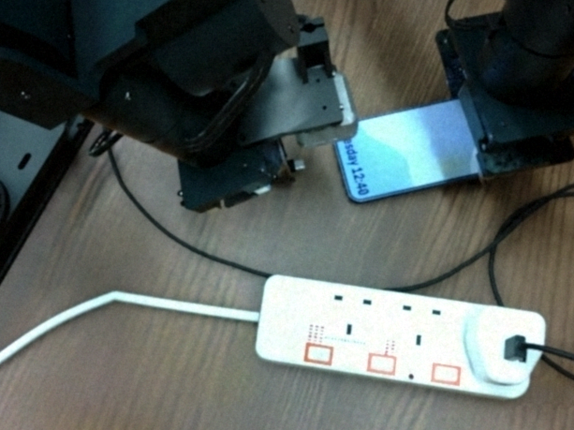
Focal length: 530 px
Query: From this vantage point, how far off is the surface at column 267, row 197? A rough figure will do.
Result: 46 cm
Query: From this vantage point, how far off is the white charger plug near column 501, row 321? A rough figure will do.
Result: 36 cm
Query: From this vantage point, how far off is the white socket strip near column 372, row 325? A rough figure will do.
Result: 39 cm
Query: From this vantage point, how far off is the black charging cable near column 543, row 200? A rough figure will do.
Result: 45 cm
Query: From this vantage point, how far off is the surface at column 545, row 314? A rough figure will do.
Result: 42 cm
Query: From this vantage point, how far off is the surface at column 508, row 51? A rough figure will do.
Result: 33 cm
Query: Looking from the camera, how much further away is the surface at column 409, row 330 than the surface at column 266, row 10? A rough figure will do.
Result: 15 cm
